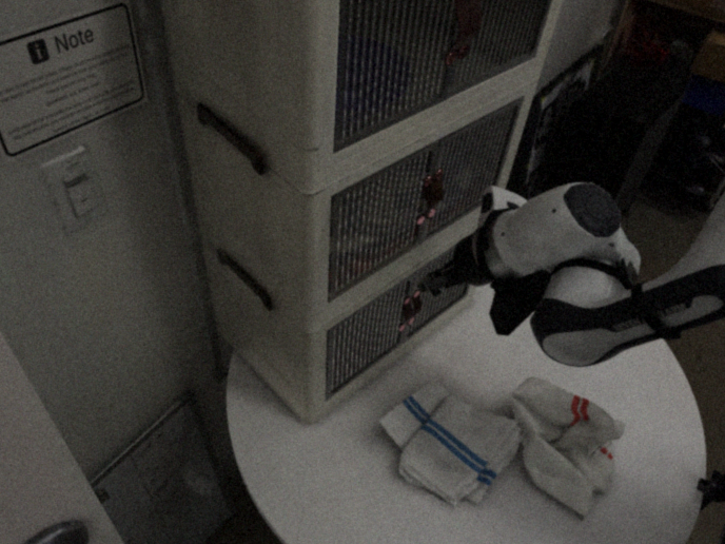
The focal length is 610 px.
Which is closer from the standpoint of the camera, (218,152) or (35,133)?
(35,133)

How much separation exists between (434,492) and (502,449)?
137 mm

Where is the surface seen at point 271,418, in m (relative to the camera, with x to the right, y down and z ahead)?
(-0.166, 0.265, 1.108)

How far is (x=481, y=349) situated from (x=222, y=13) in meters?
0.826

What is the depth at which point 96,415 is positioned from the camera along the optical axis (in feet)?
3.602

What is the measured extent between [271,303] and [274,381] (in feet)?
0.761

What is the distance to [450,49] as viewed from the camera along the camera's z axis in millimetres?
728

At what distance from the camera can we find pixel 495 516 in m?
1.008

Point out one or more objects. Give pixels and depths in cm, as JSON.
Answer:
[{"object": "white cabinet", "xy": [375, 335], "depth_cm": 109.0}, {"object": "white towel", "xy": [485, 442], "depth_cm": 105.2}]

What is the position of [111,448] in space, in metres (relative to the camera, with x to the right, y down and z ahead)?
(-0.488, 0.343, 1.182)

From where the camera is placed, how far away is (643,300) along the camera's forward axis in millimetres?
617

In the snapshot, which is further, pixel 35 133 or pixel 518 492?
pixel 518 492

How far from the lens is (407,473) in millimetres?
1034

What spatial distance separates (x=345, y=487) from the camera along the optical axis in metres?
1.026

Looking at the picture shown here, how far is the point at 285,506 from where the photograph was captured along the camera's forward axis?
99.7cm

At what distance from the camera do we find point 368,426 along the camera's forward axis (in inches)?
43.65

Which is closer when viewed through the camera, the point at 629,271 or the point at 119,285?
the point at 629,271

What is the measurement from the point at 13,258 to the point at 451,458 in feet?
2.422
